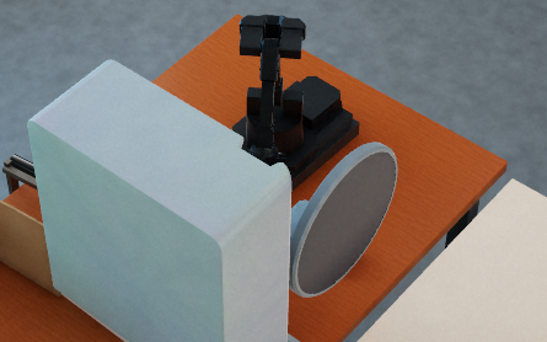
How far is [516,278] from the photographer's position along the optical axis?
252.1cm

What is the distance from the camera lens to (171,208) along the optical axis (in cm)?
200.4

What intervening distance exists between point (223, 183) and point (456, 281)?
0.643 meters

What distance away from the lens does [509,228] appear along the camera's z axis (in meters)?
2.599

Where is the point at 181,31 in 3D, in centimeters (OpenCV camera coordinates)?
(-26.1, -39.5, 403.9)

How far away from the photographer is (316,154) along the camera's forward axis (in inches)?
104.53

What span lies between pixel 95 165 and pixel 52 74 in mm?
1896

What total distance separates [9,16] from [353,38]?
0.987 meters

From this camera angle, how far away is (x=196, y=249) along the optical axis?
201.8 cm

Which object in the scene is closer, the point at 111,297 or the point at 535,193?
the point at 111,297

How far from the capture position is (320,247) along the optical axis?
226.1 centimetres

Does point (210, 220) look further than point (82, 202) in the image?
No

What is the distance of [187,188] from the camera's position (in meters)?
2.029

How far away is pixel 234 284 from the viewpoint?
206.0cm

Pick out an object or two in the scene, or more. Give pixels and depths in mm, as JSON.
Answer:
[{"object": "washing machine door", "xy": [318, 240], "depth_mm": 2242}]

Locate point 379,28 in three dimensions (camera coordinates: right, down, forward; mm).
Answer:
(299, -401, 4052)

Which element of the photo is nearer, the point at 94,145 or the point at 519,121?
the point at 94,145

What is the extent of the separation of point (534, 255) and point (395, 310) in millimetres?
281
